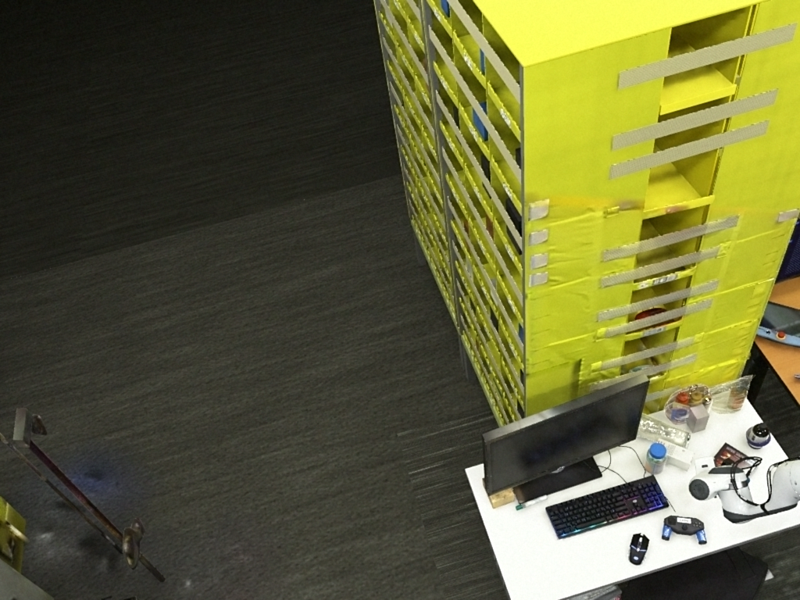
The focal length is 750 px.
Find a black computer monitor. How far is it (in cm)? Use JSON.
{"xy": [554, 440], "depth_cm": 266.1}
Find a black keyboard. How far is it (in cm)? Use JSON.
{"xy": [601, 514], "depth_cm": 279.4}
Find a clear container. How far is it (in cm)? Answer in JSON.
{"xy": [676, 411], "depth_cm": 295.7}
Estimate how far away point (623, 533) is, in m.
2.765
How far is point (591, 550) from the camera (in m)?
2.741
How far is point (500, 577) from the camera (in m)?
3.450
